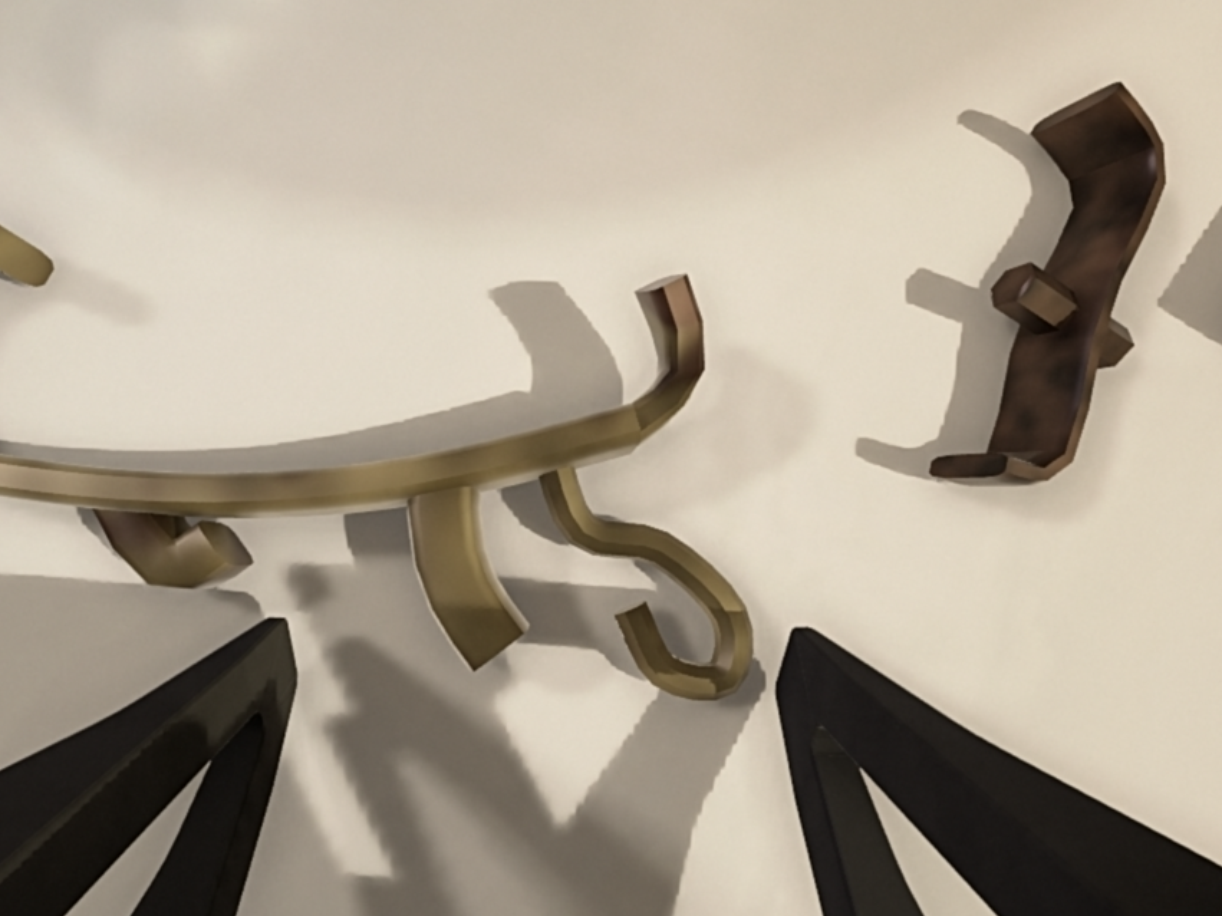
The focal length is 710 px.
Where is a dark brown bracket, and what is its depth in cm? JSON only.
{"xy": [1096, 249], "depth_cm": 11.5}
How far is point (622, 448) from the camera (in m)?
0.107
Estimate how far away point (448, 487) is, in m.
0.105
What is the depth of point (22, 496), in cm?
10.6
